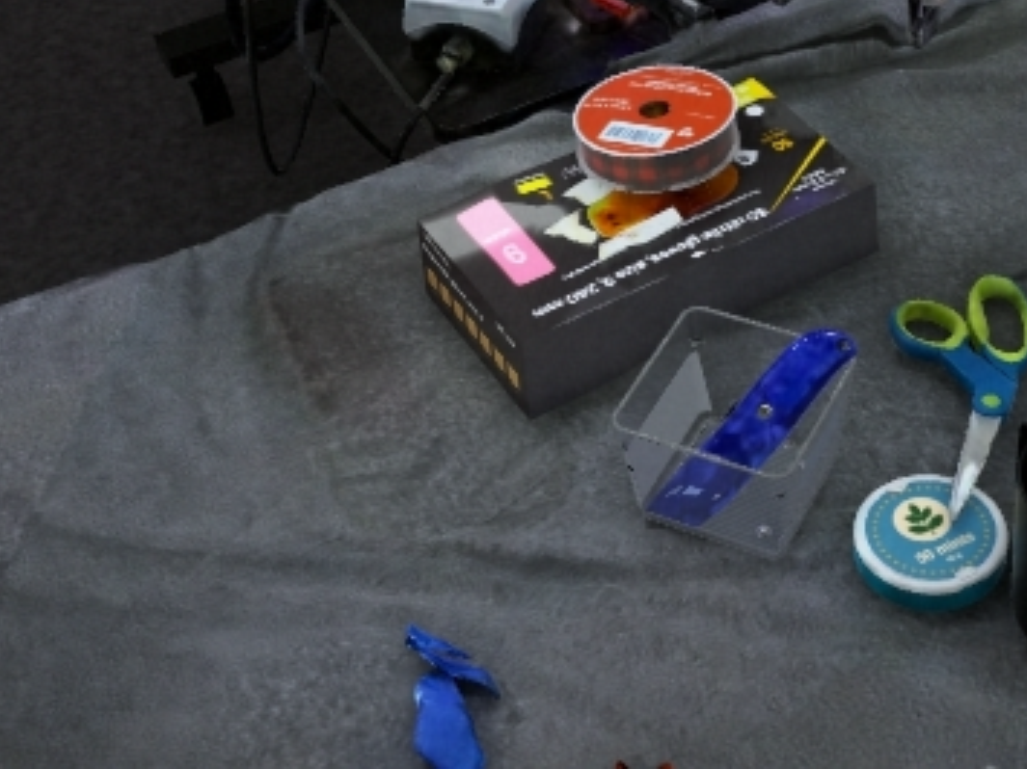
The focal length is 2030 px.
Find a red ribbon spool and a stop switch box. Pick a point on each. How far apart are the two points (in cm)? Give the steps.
Red ribbon spool: at (675, 143), depth ~ 118.6 cm
Stop switch box: at (499, 4), depth ~ 137.4 cm
Difference in the image plane ~ 15.3 cm
Depth difference = 137.4 - 118.6 = 18.8 cm
Total distance = sqrt(difference in the image plane**2 + depth difference**2) = sqrt(15.3**2 + 18.8**2) = 24.2 cm
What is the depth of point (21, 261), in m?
2.408
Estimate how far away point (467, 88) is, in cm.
139.6
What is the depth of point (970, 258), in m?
1.229
